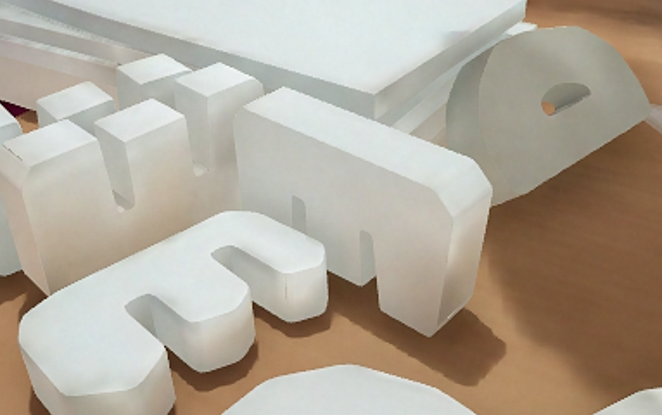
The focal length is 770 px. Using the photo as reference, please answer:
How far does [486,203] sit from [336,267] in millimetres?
43

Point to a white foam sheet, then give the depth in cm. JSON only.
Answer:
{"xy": [374, 52], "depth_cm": 20.6}

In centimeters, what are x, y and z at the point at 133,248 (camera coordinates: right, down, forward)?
(-4.9, 1.0, 19.2)

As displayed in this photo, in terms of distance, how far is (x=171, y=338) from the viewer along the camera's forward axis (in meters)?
0.169

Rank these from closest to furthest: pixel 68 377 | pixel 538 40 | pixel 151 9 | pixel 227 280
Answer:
pixel 68 377 < pixel 227 280 < pixel 538 40 < pixel 151 9

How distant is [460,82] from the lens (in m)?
0.215

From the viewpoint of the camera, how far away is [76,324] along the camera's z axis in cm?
16.0

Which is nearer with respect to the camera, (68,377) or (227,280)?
(68,377)

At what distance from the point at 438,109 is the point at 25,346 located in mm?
126

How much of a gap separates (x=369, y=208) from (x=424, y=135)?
0.049m

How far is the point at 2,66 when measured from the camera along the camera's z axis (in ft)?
0.891

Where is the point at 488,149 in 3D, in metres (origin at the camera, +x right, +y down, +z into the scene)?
(0.041, -0.015, 0.199)

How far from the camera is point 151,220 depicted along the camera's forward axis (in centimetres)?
19.2

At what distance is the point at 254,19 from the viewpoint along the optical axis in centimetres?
23.0

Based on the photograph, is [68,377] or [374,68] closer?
[68,377]

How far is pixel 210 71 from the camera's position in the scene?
7.90 inches

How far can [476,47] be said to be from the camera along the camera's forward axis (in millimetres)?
221
